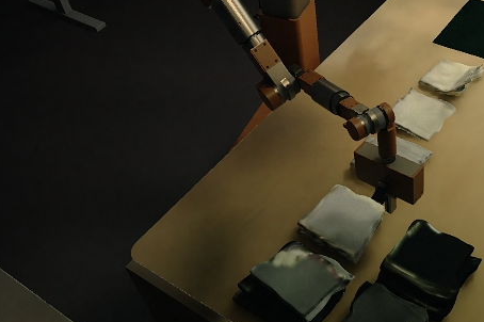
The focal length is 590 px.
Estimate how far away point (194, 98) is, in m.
2.971
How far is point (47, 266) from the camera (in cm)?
233.3
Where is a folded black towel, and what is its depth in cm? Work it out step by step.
Location: (432, 272)
Opposite edges: (396, 243), (456, 275)
Span in pixels = sqrt((456 - 396)^2 + (275 - 243)^2) = 68 px
Actual span: about 14.9 cm
Distance from the camera = focal length * actual span / span in pixels = 590 * 14.9 / 68 = 129.3 cm
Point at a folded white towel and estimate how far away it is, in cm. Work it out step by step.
Location: (407, 110)
Opposite edges: (396, 102), (442, 125)
Span in pixels = sqrt((442 - 396)^2 + (125 - 102)^2) = 51 px
Actual span: about 14.6 cm
Distance from the camera = focal length * actual span / span in pixels = 590 * 14.6 / 51 = 168.9 cm
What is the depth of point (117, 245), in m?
2.377
